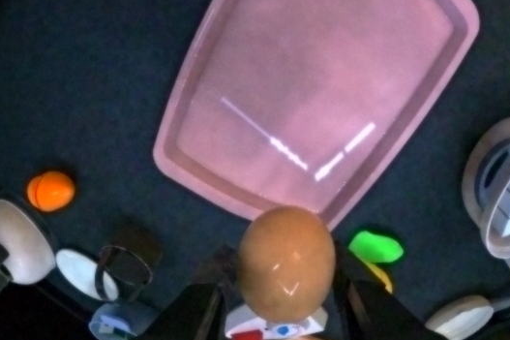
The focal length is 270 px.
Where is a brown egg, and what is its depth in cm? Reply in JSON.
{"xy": [276, 258], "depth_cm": 9.0}
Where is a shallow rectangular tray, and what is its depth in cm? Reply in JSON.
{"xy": [384, 42], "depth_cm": 14.6}
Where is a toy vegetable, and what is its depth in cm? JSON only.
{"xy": [365, 243], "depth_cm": 22.8}
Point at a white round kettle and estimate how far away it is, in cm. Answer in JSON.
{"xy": [8, 232], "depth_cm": 19.8}
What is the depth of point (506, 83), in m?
0.151
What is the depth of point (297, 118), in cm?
17.5
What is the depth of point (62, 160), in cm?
19.9
